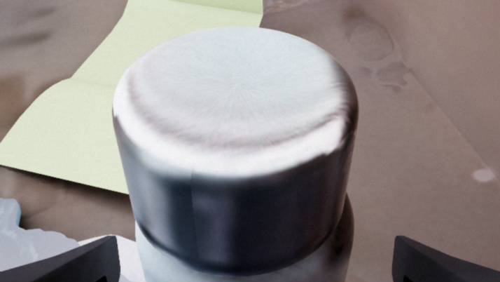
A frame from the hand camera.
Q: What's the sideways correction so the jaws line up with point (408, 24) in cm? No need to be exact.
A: right 11
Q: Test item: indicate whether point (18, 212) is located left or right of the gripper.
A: left
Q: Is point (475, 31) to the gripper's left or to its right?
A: right
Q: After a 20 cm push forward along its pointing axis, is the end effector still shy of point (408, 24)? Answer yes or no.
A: yes
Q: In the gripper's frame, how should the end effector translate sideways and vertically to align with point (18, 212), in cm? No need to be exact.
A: left 15, then down 7
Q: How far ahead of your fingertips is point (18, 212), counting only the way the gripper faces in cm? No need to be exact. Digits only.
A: 16
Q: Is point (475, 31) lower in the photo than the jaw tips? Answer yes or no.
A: no
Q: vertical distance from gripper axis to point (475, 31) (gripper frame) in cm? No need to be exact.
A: up 3
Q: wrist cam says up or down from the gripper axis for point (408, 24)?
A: up
